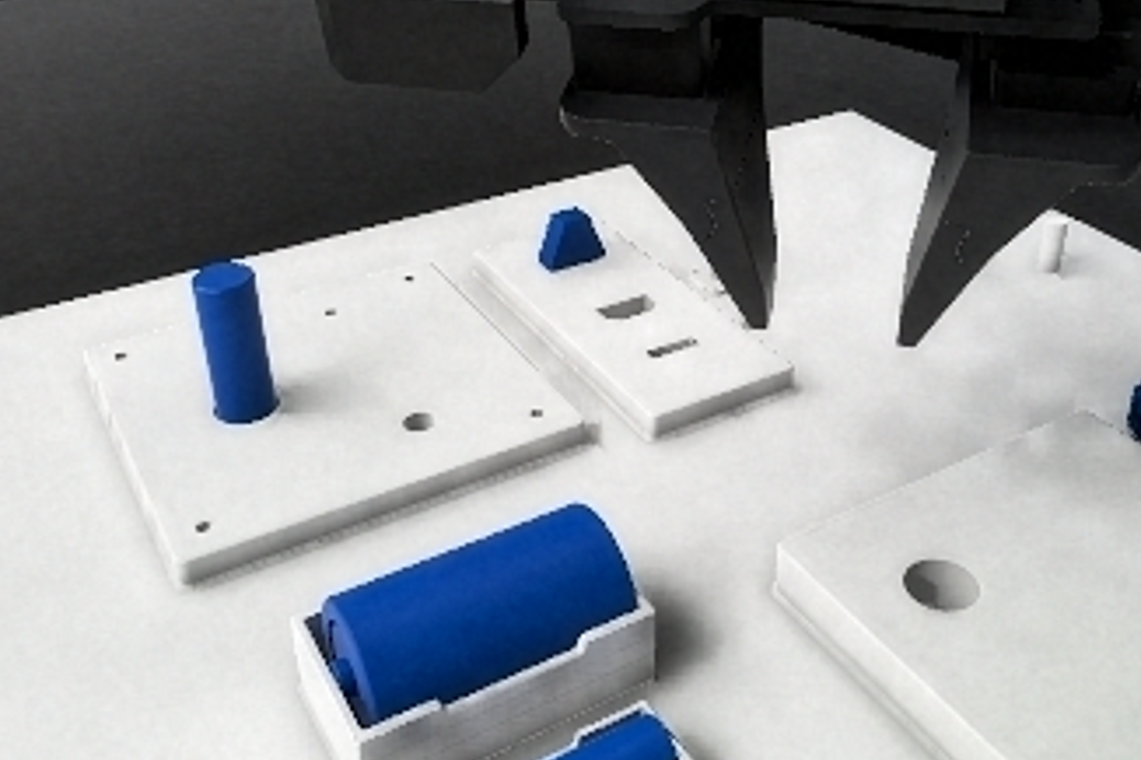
To pick up the large blue cylinder at <502, 579>, how wide is it across? Use a full sentence.
To grasp the large blue cylinder at <502, 579>, the gripper must open about 0.028 m.
From where the camera stands, is the large blue cylinder at <502, 579> or the blue cylinder at <246, 390> closer? Use a full sentence.
Measured from the camera, the closer of the large blue cylinder at <502, 579> and the blue cylinder at <246, 390> is the large blue cylinder.
What is the longest dimension of the large blue cylinder at <502, 579>? Use a full sentence.
The longest measurement of the large blue cylinder at <502, 579> is around 0.062 m.
Between the blue cylinder at <246, 390> and the large blue cylinder at <502, 579>, how far is it? Use a full sentence.
In the real scene, the large blue cylinder at <502, 579> and the blue cylinder at <246, 390> are separated by 0.119 m, point to point.
